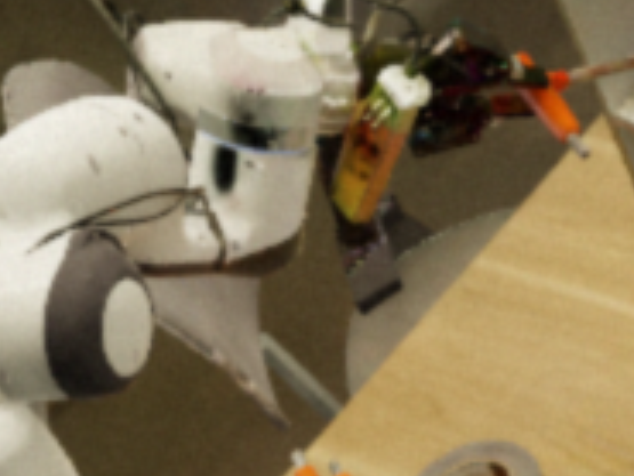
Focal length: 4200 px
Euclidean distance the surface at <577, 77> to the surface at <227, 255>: 0.41 m
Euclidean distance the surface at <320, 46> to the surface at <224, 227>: 0.19 m
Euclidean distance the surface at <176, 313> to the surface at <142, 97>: 0.65 m
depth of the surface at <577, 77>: 3.49 m
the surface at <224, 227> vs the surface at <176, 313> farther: the surface at <176, 313>
